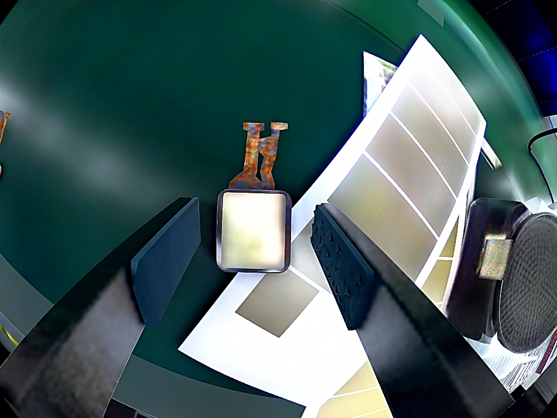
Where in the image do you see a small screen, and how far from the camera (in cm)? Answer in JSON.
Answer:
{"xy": [251, 211], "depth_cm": 10.3}

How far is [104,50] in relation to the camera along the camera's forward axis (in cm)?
8.7

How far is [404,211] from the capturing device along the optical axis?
12.1 centimetres

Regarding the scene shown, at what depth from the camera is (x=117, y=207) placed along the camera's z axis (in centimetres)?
9.5

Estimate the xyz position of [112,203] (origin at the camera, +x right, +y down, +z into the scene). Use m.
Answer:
(-0.083, -0.003, 0.094)

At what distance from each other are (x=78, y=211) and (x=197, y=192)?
70 mm

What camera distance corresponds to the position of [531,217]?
0.095 metres

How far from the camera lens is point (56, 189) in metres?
0.085

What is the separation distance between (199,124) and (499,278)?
20.5cm

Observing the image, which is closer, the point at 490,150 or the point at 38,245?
the point at 38,245

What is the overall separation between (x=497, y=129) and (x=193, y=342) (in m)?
0.335

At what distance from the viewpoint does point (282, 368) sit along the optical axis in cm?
10.8

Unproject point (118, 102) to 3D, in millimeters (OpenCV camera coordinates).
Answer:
(-85, -57, 92)

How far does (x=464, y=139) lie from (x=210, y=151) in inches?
7.35

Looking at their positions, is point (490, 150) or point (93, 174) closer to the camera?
point (93, 174)

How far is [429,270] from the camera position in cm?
12.8

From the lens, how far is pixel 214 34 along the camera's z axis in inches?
4.00
